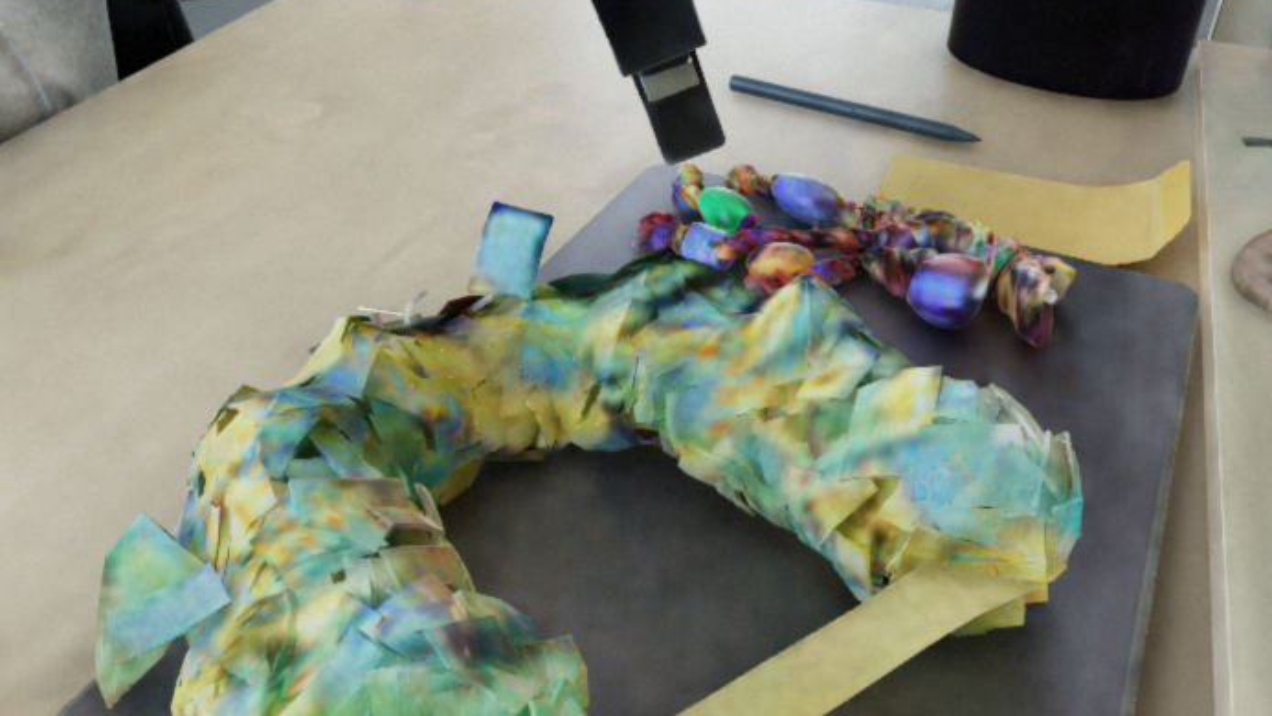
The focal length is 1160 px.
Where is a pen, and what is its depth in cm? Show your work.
Pixel: (764, 92)
Endpoints: (728, 81), (981, 140)
Size in pixels = sqrt((981 - 728)^2 + (140 - 81)^2) = 260 px
Actual size ≈ 14.4 cm
Depth = focal length * actual size / size in pixels = 1160 * 14.4 / 260 = 64.2 cm
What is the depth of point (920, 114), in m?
0.64
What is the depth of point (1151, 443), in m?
0.39
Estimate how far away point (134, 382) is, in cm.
42.4
